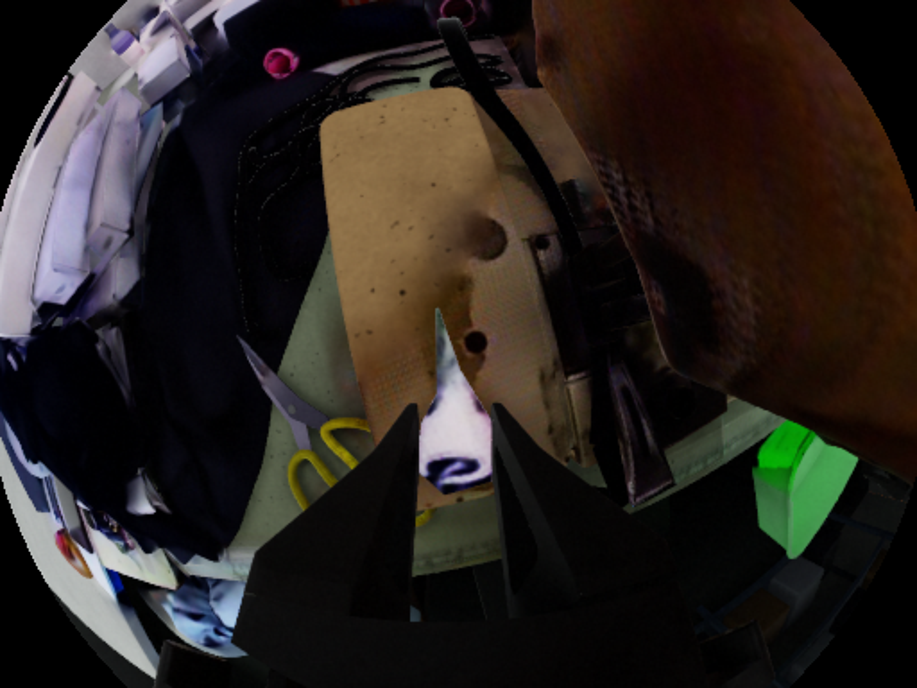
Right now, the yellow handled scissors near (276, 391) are 20.2 cm from the gripper tips.
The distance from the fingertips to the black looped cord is 12.6 cm.
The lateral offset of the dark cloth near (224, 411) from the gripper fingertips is 20.8 cm to the left.
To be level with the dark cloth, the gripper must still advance 9.6 cm.
